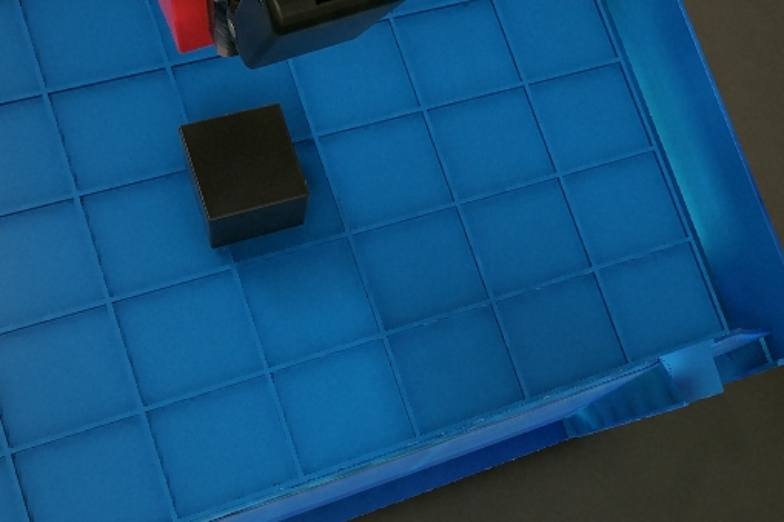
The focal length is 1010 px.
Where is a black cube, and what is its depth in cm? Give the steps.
Pixel: (253, 185)
Endpoints: (229, 113), (262, 235)
Apparent span = sqrt((262 - 229)^2 + (235 - 113)^2) = 126 px
Actual span ≈ 4.6 cm
Distance = focal length * actual span / apparent span = 1010 * 4.6 / 126 = 36.9 cm
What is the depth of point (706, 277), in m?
0.409
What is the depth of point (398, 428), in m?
0.369
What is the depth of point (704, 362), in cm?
40.0
